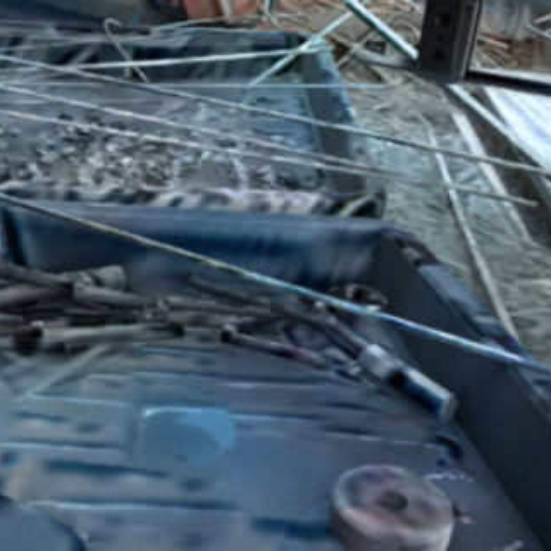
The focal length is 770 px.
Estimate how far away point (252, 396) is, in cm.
26.5
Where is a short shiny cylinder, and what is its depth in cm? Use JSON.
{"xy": [369, 362], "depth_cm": 27.9}
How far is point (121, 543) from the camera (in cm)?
19.8
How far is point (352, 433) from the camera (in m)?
0.249
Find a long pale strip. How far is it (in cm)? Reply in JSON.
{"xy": [453, 90], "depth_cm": 47.1}
